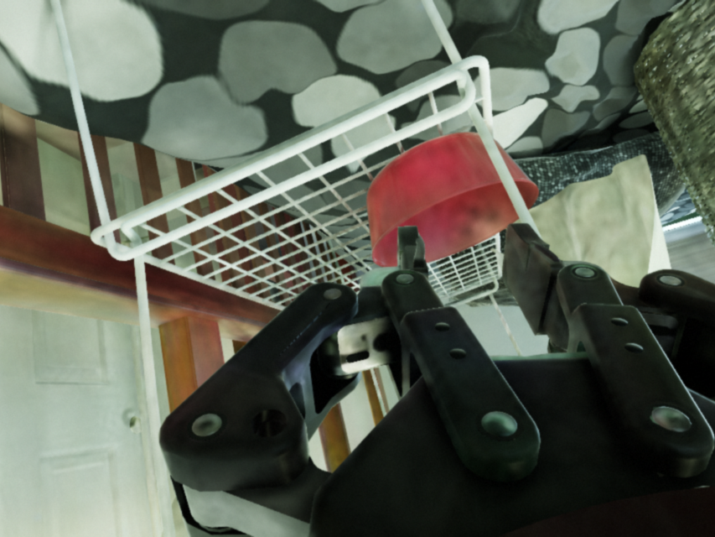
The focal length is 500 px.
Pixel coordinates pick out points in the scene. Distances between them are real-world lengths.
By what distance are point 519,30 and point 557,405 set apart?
1.596ft

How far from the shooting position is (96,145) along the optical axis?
1.903 feet

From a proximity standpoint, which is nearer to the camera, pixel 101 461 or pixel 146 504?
pixel 101 461

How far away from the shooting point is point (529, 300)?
0.149 metres

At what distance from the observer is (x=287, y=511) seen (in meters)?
0.079

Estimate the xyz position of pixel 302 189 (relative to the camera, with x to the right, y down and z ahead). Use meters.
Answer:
(-0.072, -0.104, 0.658)

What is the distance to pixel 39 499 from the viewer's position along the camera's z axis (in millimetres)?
1245

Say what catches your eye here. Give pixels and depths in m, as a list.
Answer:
- white wire shelf rack (257, 198): 0.282 m

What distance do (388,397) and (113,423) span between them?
854mm

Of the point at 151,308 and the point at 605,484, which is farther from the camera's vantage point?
the point at 151,308

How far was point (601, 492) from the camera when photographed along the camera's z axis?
0.071 metres

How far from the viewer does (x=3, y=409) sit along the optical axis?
48.29 inches

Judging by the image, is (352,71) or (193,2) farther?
(352,71)

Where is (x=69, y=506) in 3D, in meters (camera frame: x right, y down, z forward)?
(-0.750, 0.620, 1.323)

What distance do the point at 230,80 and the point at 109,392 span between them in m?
1.443

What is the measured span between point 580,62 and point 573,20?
0.173 feet

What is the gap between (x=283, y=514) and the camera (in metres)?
0.078

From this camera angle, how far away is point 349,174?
0.603 meters
